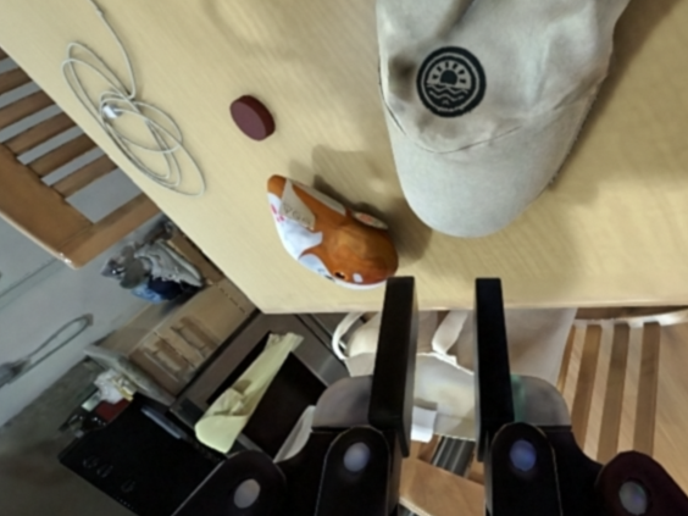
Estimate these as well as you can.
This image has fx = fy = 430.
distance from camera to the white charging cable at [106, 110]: 22.1 in
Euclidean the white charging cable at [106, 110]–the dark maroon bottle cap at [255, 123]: 10.6 in
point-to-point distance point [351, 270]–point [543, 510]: 11.7 in
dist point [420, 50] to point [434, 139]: 1.9 in
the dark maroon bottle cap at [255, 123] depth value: 15.1 in
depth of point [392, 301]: 4.4 in
